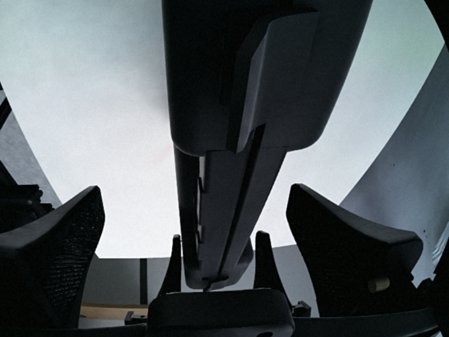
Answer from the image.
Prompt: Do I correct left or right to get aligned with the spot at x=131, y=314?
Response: left

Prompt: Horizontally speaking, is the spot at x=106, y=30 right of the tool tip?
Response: Nope.

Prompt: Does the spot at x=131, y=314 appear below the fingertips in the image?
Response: Yep.

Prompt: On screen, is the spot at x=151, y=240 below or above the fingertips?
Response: Below.

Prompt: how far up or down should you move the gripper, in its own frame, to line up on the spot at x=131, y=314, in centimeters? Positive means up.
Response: -13.3

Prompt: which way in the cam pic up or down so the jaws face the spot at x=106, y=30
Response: up

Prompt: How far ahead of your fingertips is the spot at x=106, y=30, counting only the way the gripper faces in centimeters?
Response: 17.8

